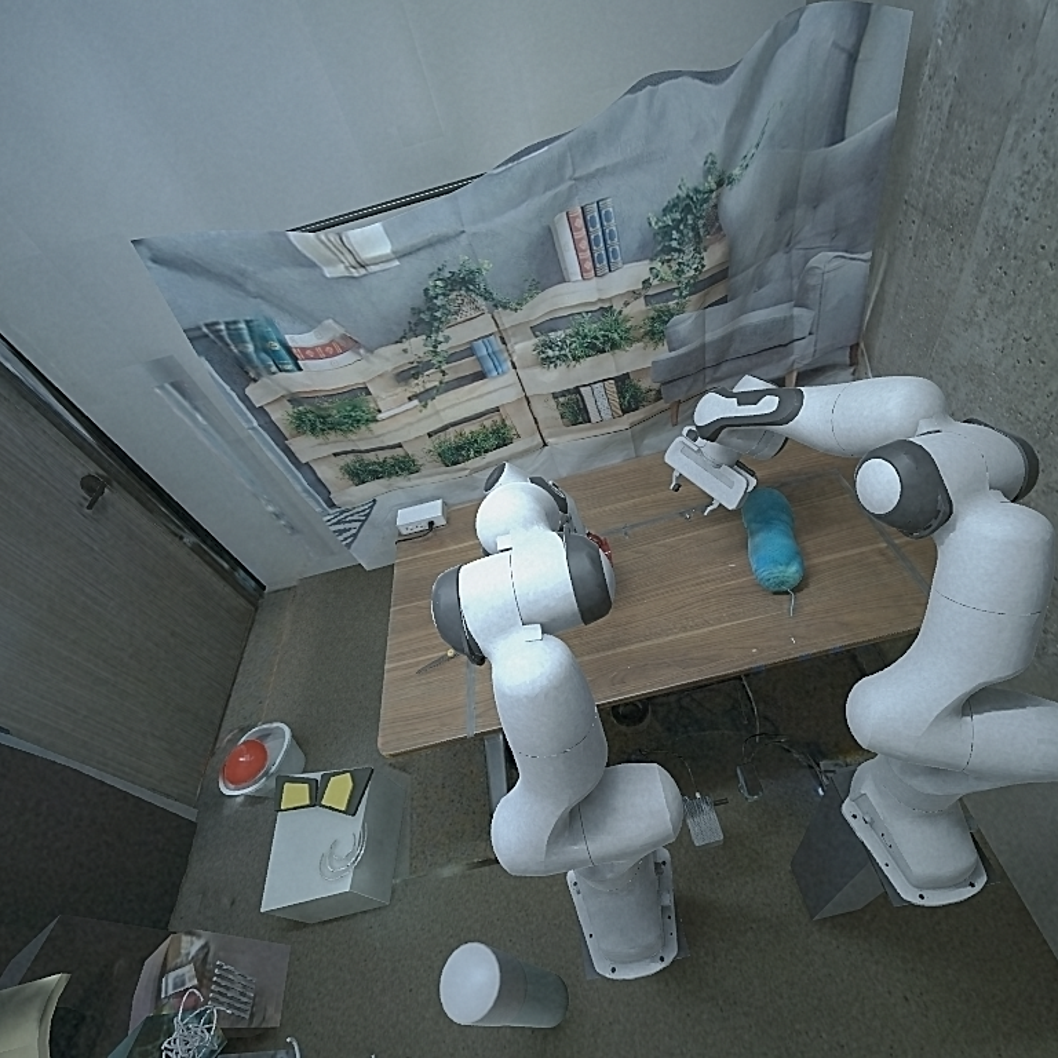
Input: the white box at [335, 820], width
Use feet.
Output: about 1.3 feet
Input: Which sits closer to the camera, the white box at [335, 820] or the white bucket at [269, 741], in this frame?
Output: the white box
